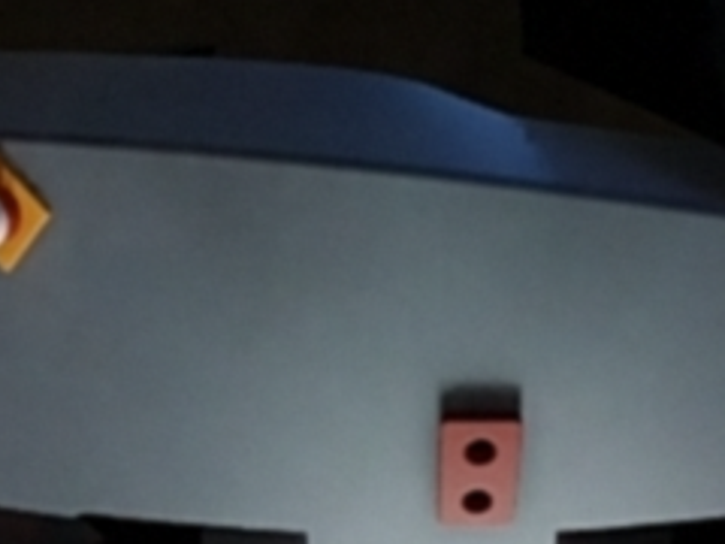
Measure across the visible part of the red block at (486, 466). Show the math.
Physical span ≈ 2.6 cm
Opposite edges: (438, 466), (519, 466)
Span in the image = 519 - 438 = 81 px
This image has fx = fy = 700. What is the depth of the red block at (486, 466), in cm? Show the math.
Depth = focal length * physical span / span in the image = 700 * 2.6 / 81 = 22.5 cm
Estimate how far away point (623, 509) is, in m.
0.228
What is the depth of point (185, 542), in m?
0.112
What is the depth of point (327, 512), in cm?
22.9
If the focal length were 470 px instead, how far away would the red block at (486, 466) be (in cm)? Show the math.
Depth = focal length * physical span / span in the image = 470 * 2.6 / 81 = 15.1 cm
